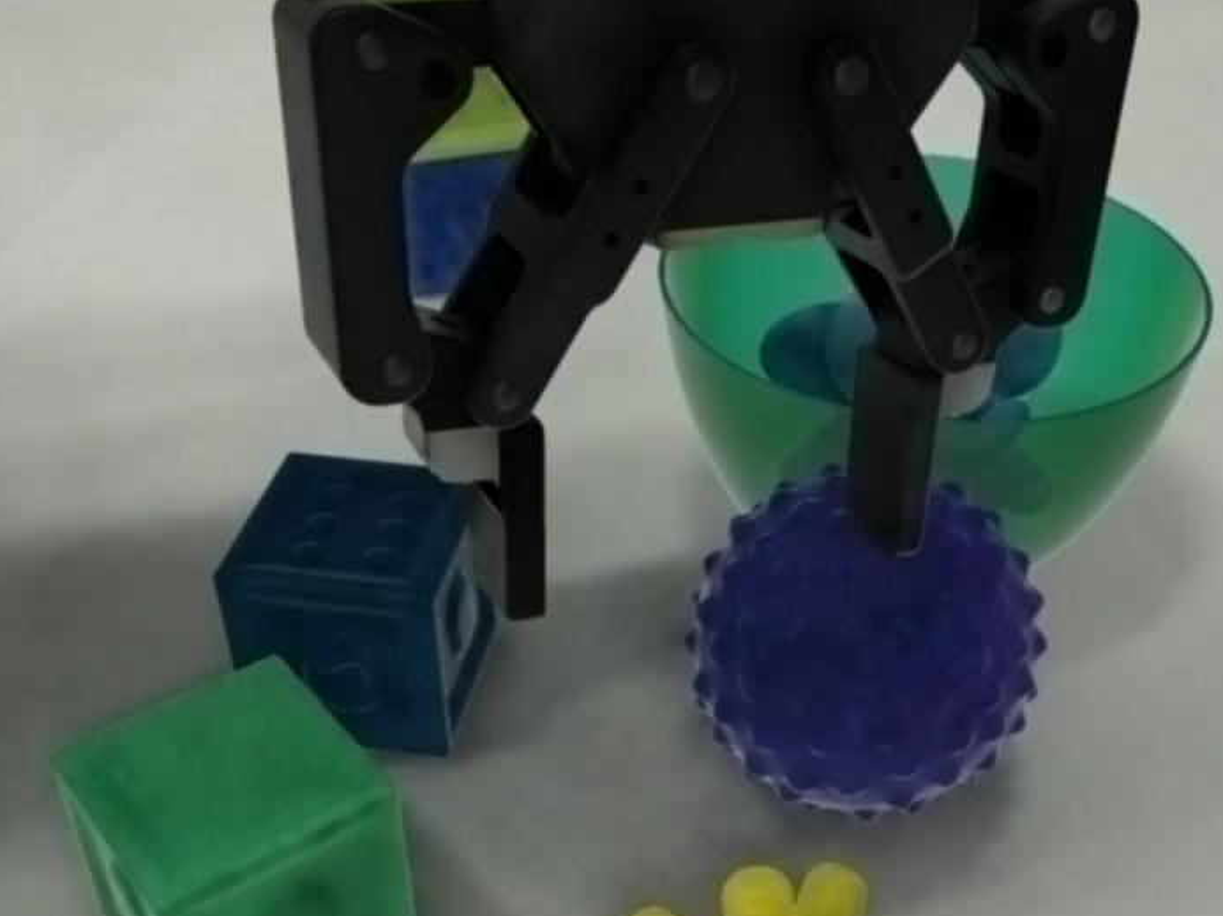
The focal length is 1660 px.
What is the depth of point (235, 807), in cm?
34.4
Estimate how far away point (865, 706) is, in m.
0.36
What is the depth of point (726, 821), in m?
0.41
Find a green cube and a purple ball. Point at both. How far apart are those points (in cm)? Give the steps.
Green cube: at (244, 872), depth ≈ 33.1 cm
Purple ball: at (825, 715), depth ≈ 36.6 cm
Gap across the image ≈ 12.2 cm
Depth gap = 36.6 − 33.1 = 3.5 cm
Total distance = √(gap across the image² + depth gap²) = √(12.2² + 3.5²) = 12.7 cm
